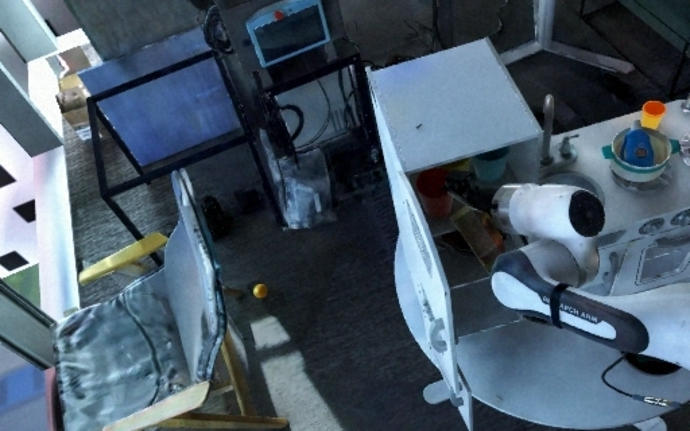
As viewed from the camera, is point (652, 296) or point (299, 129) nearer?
point (652, 296)

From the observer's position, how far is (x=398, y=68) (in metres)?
1.228

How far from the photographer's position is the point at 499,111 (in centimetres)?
111.0

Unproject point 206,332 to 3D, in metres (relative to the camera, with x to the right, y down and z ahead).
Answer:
(-0.444, 0.375, 1.948)

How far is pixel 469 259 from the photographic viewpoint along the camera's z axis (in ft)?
4.826

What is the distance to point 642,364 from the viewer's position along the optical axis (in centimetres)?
160.4

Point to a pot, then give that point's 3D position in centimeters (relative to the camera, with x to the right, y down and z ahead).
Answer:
[639,174], at (65.4, -9.1, 134.5)

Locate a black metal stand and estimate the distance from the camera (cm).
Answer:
[294,69], 258.0 cm

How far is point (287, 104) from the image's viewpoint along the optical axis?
2688mm

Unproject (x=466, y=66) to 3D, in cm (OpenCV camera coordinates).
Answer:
(24.0, -29.3, 119.3)

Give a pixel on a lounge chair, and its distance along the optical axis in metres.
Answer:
(144,360), 2.266 metres

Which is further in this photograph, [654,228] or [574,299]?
[654,228]

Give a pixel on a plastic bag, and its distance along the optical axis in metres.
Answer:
[318, 186], 2.977 metres

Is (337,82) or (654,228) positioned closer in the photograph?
(654,228)

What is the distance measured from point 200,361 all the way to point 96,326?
648 mm

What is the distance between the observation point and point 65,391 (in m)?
2.237

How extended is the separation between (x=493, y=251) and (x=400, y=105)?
1.095ft

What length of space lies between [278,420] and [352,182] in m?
1.219

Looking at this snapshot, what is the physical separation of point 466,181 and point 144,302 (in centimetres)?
170.8

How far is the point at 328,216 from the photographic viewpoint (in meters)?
3.014

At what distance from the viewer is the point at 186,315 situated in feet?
7.151
